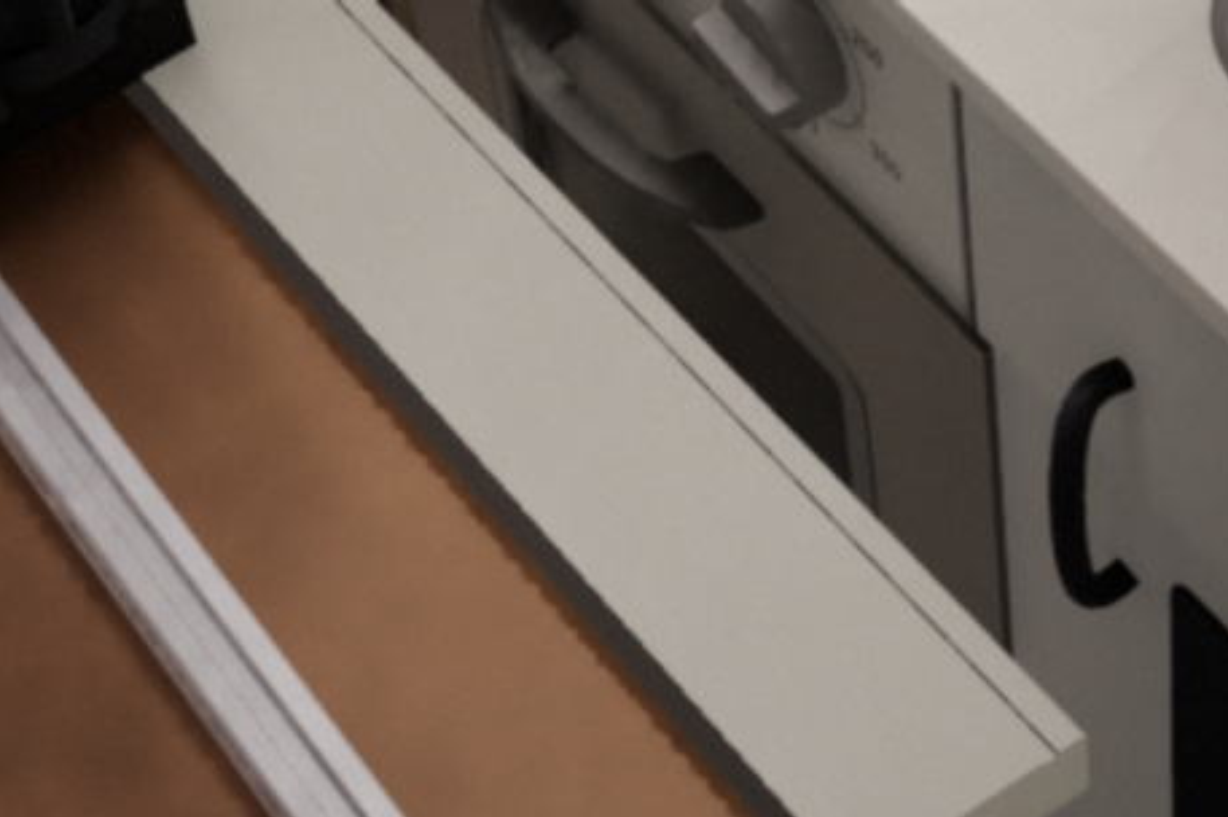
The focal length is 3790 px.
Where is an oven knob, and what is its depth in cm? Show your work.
Location: (751, 41)
Edge pixels: (731, 90), (826, 19)
Size in the image = sqrt((826 - 731)**2 + (90 - 19)**2) = 119 px
True size ~ 3.1 cm
Depth = focal length * true size / size in the image = 3790 * 3.1 / 119 = 98.7 cm
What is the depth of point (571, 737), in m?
0.827
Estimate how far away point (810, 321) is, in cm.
106.4
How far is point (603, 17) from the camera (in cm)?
108.9
